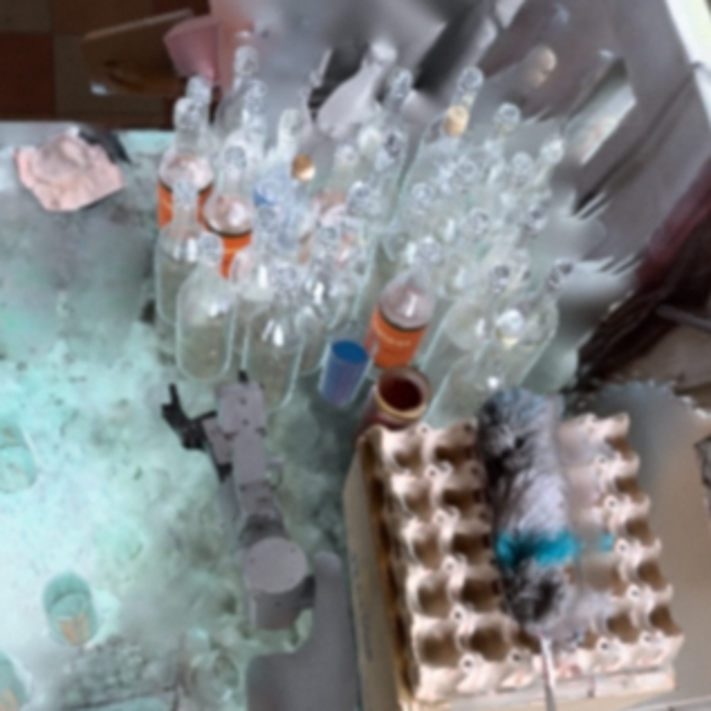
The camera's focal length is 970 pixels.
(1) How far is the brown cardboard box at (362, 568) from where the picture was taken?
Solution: That's 1.105 meters.
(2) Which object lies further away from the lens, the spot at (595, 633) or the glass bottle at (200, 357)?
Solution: That's the glass bottle at (200, 357).
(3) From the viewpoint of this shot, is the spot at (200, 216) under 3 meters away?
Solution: Yep.
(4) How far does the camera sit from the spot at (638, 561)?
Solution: Approximately 1.051 meters.
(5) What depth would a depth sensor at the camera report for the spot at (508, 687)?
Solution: It's roughly 0.987 meters from the lens.
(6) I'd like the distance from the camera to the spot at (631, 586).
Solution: That's 1.005 meters.
